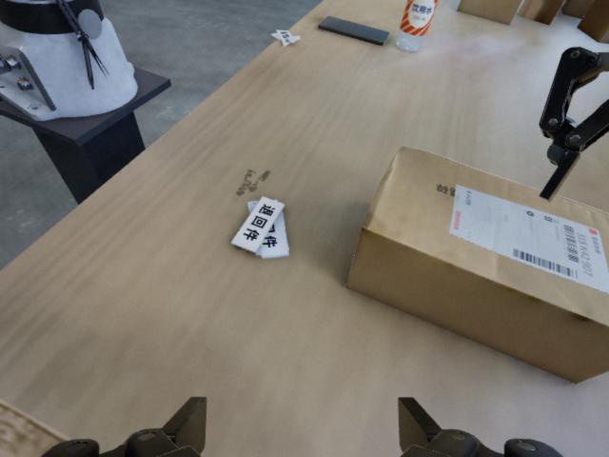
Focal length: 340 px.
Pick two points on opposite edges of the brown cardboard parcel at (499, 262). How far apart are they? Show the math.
Actual size ≈ 16.6 cm
Edges: (468, 338), (531, 187)
Size in the image = √((531 - 468)² + (338 - 187)²) = 164 px
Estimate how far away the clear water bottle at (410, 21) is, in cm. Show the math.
Actual size ≈ 6.2 cm
Edges: (401, 19), (429, 27)
Size in the image = √((429 - 401)² + (27 - 19)²) = 29 px
Depth = focal length · actual size / size in the image = 340 · 6.2 / 29 = 72.7 cm
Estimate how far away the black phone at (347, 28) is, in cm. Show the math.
Actual size ≈ 16.2 cm
Edges: (321, 21), (386, 39)
Size in the image = √((386 - 321)² + (39 - 21)²) = 67 px
Depth = focal length · actual size / size in the image = 340 · 16.2 / 67 = 82.2 cm
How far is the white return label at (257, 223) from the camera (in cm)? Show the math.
Actual size ≈ 3.0 cm
Edges: (248, 217), (269, 230)
Size in the image = √((269 - 248)² + (230 - 217)²) = 25 px
Depth = focal length · actual size / size in the image = 340 · 3.0 / 25 = 40.8 cm
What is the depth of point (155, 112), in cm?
176.0
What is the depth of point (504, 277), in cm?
26.9
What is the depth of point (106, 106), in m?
0.49
